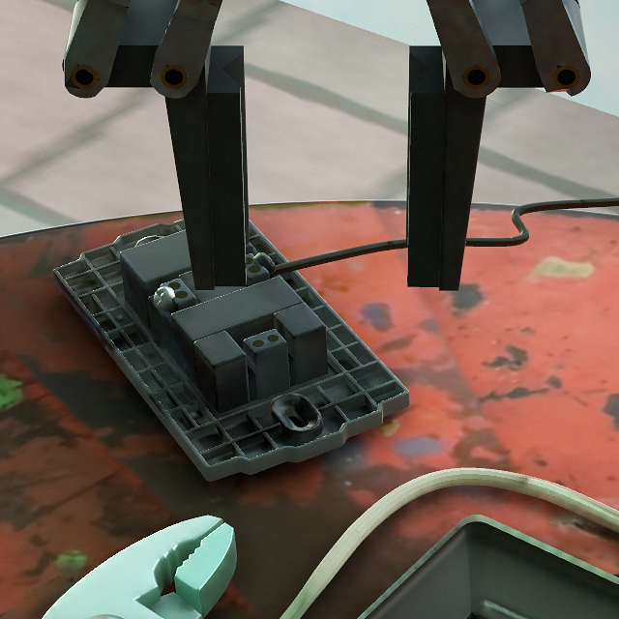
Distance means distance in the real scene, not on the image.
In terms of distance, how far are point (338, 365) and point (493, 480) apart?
0.059m

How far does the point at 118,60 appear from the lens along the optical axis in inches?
19.76

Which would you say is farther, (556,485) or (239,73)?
(556,485)

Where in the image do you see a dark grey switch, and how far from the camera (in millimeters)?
(255, 361), 598 millimeters

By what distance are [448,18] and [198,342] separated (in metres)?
0.145

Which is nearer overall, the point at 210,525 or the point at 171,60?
the point at 171,60

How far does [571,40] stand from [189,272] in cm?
17.1

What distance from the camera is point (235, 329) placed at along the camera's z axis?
1.988 feet

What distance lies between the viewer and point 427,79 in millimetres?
511

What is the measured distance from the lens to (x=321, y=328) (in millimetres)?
604

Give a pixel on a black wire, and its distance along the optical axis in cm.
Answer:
(555, 206), 66.6 cm

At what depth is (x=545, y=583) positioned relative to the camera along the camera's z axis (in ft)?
1.790

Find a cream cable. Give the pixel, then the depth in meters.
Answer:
(441, 481), 0.580 meters

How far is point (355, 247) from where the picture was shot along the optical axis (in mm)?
641

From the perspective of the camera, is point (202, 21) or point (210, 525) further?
point (210, 525)

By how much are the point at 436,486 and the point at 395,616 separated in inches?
2.00

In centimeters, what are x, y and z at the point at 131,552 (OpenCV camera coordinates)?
(-4.3, 5.9, 54.7)

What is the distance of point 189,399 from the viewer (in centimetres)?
60.9

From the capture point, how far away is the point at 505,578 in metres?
0.548

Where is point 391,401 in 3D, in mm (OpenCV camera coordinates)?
(22, 25, 600)
